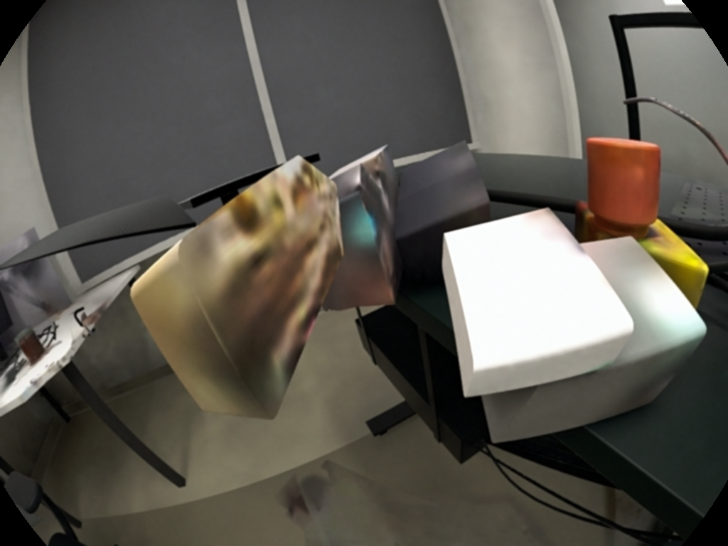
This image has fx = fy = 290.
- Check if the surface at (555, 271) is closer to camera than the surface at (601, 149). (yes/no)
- Yes
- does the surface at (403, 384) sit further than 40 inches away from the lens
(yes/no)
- No
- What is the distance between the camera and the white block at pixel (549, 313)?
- 2.3 inches
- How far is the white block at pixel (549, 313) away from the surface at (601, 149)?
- 3.8 inches
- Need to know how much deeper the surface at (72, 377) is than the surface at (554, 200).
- 12.9 inches
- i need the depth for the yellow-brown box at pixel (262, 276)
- 2.3 inches
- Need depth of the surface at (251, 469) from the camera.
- 34.8 inches
